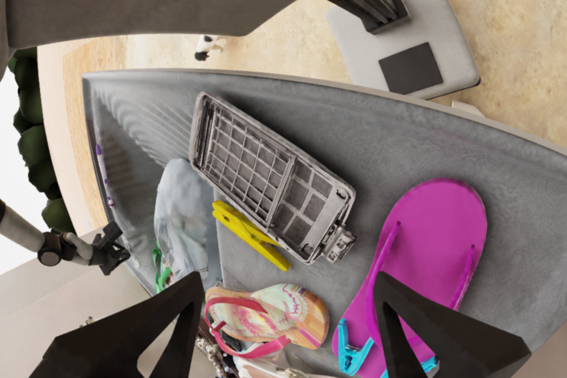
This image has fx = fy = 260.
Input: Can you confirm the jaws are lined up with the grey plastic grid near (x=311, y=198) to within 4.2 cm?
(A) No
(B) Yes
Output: B
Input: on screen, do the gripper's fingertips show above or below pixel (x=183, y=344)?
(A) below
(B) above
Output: B
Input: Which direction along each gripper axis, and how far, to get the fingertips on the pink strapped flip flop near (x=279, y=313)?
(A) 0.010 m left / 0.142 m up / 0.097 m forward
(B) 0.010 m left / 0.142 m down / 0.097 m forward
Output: B
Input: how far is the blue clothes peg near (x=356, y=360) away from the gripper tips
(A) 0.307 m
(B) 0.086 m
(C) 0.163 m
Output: C
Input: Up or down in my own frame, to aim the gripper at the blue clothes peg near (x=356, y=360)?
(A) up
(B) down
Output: B
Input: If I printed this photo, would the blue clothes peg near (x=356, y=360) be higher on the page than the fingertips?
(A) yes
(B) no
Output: B
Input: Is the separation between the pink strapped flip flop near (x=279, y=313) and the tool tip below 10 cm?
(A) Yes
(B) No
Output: B
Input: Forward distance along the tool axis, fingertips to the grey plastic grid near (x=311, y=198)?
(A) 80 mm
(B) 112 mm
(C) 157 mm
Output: A
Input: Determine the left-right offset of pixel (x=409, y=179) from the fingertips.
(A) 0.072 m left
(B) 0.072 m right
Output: B
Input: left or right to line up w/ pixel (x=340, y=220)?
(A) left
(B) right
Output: B
